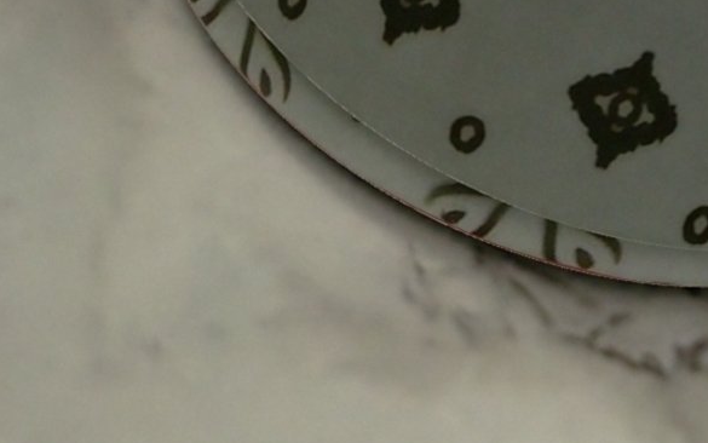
What's the range from the camera to the spot at <643, 162>? I need it in cm.
approx. 15.2 cm

How far is the spot at <706, 274> from the spot at <7, 122>? I need it in cm.
approx. 7.9 cm

Find the depth of the spot at <314, 360>. I need it in cm.
approx. 15.4 cm

Calculate the distance from the spot at <643, 162> to the spot at <600, 57>. I need it in cm.
approx. 1.4 cm

distance camera the spot at <706, 274>
I need it in cm.
approx. 16.5 cm

Give the depth of the spot at <600, 57> relative to the camera. I need it in cm.
approx. 14.4 cm

